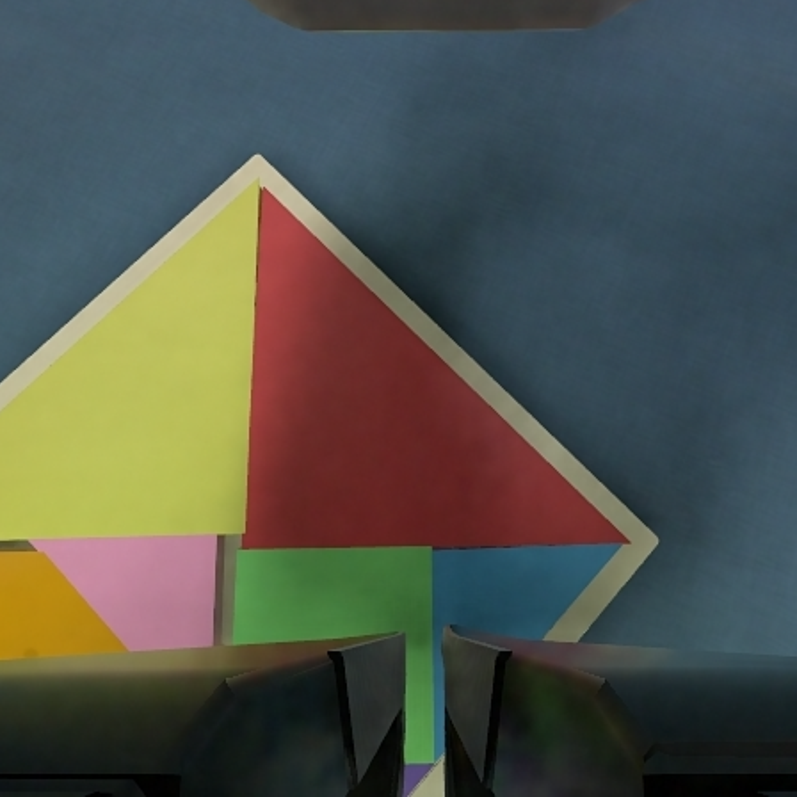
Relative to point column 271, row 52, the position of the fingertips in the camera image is lower.
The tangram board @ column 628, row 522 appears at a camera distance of 0.094 m.
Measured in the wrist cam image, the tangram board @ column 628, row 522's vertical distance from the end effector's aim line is 0.023 m up.
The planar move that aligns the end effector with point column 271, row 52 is 0.043 m to the left and 0.149 m up.
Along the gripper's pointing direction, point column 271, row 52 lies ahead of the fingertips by 0.018 m.
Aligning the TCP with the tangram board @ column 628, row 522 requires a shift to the right.
